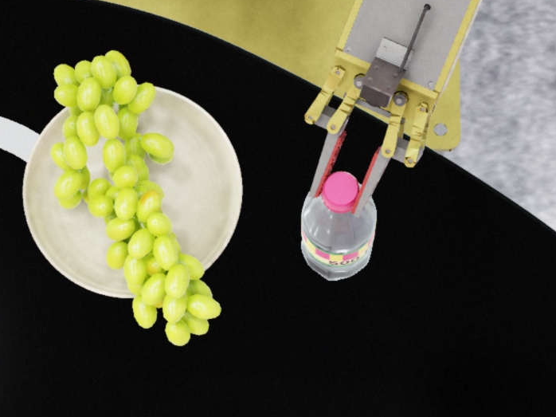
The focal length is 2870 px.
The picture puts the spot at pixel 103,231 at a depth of 2.6 m.
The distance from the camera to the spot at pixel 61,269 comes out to 2.6 m.
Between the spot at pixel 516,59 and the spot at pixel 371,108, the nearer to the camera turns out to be the spot at pixel 371,108.
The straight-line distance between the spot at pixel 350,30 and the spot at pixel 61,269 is 0.4 m.
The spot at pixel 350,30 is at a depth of 2.3 m.
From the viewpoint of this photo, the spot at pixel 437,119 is 2.7 m away.
